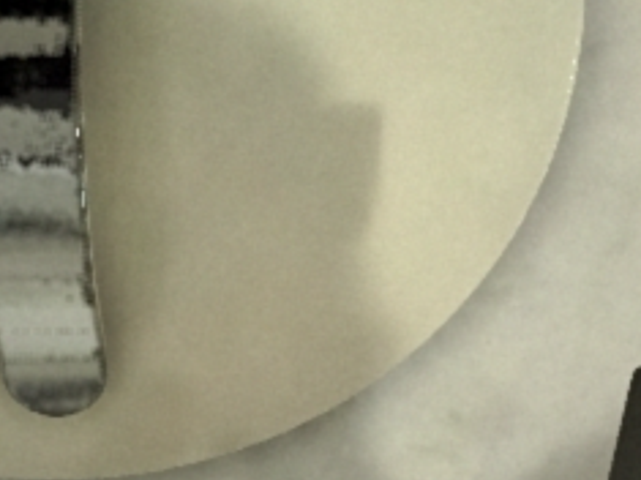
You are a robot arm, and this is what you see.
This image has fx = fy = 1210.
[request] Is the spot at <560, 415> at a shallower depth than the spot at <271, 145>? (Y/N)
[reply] N
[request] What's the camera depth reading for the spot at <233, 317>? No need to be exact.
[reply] around 26 cm
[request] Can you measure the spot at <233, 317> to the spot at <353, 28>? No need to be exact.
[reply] around 7 cm
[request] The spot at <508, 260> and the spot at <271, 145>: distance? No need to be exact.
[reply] around 7 cm
